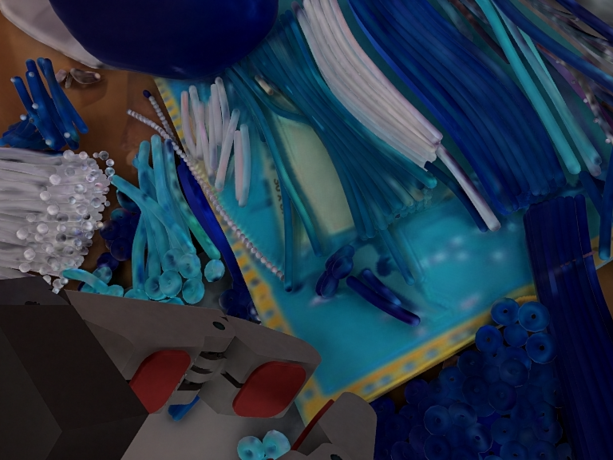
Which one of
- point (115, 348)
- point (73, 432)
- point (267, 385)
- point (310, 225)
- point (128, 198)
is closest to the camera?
point (73, 432)

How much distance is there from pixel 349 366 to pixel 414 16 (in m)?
0.258

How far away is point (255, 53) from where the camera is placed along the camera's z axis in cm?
44.1

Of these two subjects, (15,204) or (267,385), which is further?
(15,204)

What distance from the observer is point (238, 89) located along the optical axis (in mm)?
436

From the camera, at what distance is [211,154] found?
405 millimetres

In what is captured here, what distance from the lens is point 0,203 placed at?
15.03 inches

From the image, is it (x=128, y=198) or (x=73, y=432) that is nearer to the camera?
(x=73, y=432)

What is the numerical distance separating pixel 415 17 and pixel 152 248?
0.247 meters

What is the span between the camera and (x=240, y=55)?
435mm

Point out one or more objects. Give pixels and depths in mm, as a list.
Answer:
- royal blue pipe cleaners [441, 69]: 372 mm
- teal pipe cleaners [381, 183]: 341 mm
- dark blue discs [526, 323]: 278 mm

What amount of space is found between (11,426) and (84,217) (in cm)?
27.4

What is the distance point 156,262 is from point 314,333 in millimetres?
112

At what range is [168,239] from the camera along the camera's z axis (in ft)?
1.230

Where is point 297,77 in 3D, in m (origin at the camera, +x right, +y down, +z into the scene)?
(-0.006, -0.109, 0.406)

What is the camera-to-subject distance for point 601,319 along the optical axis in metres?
0.264

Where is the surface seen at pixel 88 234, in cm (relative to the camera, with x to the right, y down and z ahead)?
(-14.5, 0.3, 38.5)

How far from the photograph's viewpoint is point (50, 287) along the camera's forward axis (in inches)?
7.89
